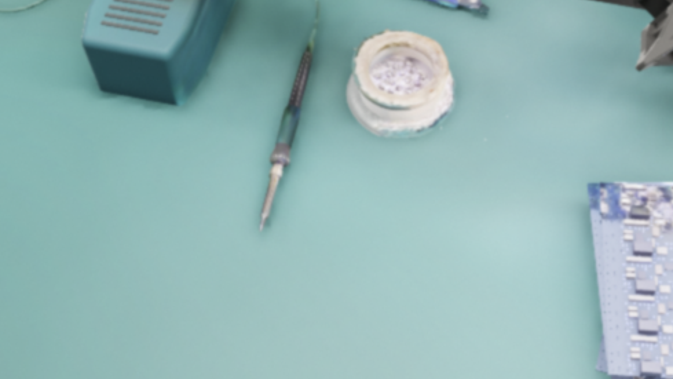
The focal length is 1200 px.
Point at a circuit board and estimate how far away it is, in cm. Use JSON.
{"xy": [661, 250], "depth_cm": 108.5}
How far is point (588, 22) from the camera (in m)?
1.306
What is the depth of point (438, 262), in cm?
114.3
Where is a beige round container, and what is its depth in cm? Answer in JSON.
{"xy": [380, 55], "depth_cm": 126.8}
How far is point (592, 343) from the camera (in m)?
1.080
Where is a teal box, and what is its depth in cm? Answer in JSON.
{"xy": [169, 21], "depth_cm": 123.9}
